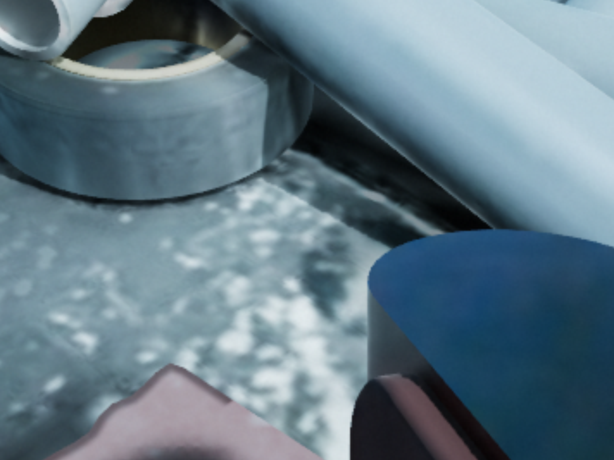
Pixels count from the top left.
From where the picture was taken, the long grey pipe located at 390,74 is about 143 millimetres away.
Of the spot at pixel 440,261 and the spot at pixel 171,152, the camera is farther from the spot at pixel 171,152.
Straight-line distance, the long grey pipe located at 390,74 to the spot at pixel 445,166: 16 millimetres.
